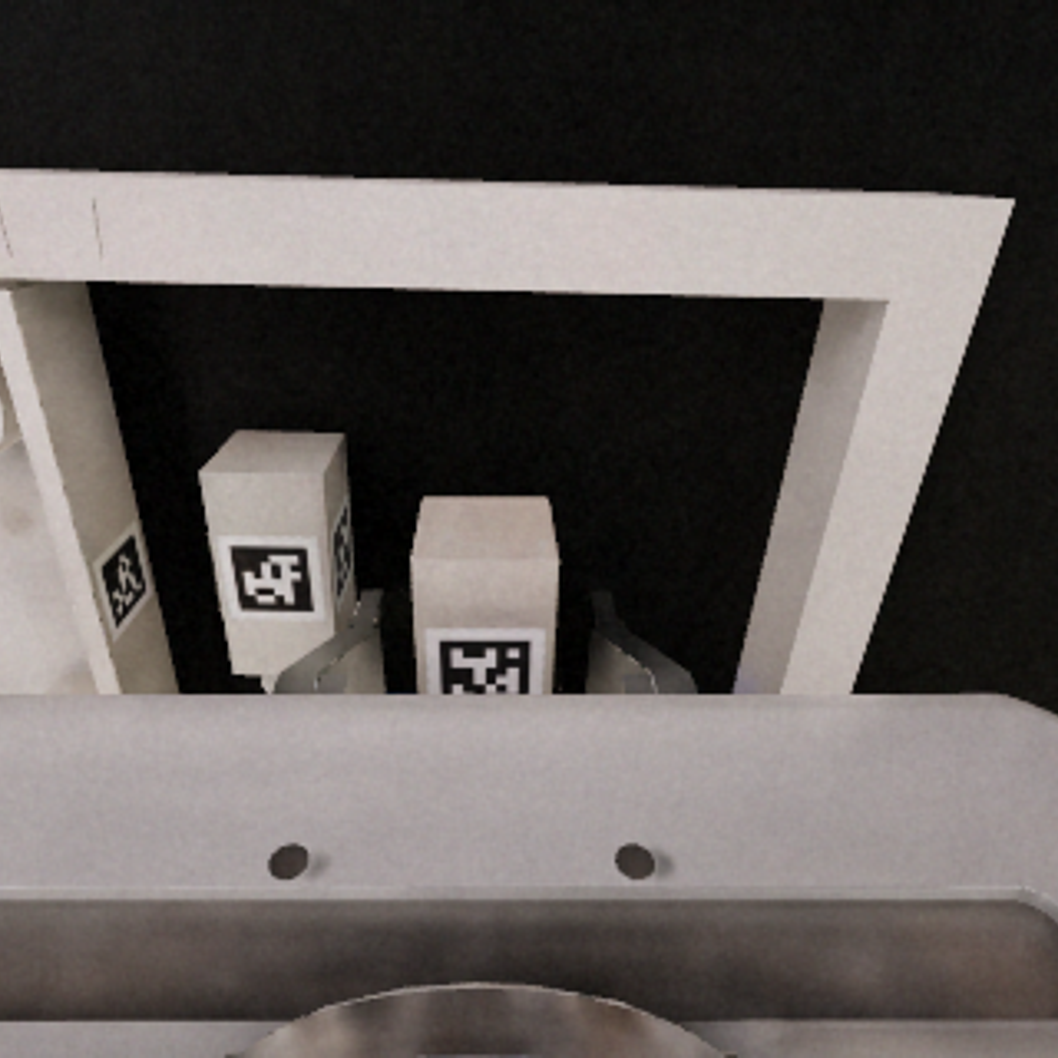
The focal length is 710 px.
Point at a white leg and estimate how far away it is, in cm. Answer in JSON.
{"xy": [490, 593], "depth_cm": 14.6}
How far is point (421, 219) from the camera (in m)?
0.145
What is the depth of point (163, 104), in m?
0.161
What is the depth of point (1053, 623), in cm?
22.8
